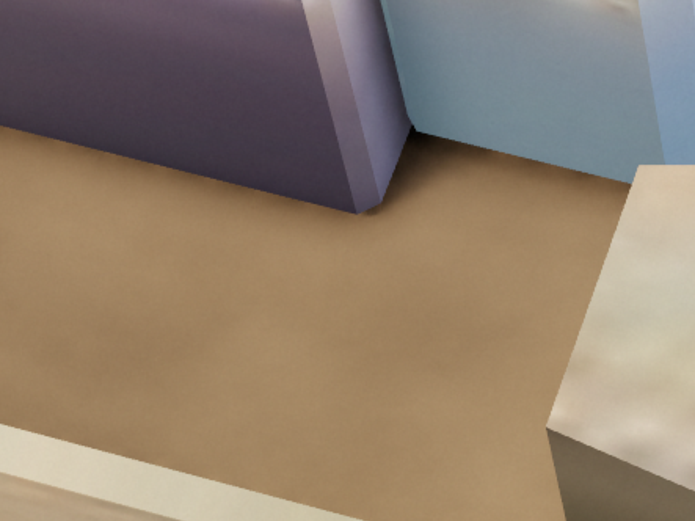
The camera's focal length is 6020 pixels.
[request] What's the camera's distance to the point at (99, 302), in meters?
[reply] Approximately 0.636 m
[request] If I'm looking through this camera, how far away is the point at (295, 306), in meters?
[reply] Approximately 0.633 m
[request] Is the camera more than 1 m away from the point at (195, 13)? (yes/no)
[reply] No
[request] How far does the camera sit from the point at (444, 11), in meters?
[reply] Approximately 0.612 m
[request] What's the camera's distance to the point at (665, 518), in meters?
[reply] Approximately 0.556 m
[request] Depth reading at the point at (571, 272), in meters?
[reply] Approximately 0.631 m
